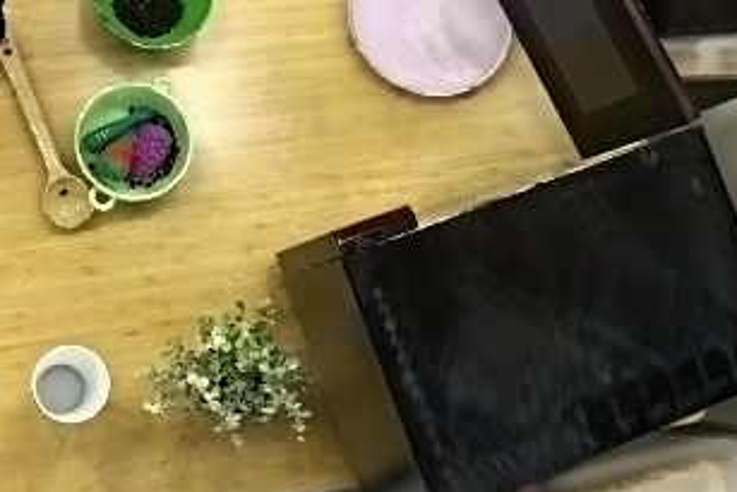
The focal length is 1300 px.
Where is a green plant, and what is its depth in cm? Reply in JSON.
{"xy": [241, 366], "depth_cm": 151.1}
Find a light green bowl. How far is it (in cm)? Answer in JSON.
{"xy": [157, 99], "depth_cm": 172.3}
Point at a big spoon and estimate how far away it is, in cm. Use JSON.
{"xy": [70, 217], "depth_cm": 170.0}
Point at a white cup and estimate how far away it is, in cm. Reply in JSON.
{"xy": [56, 385], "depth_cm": 166.0}
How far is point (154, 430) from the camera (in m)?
1.677
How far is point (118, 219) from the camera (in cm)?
171.5
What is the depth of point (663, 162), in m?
1.543
